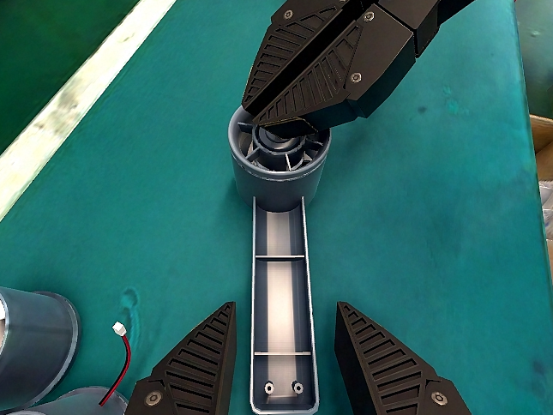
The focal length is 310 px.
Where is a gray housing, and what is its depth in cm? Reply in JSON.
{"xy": [279, 267], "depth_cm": 19.0}
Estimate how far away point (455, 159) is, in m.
0.24
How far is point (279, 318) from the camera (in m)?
0.17
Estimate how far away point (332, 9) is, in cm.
14.4
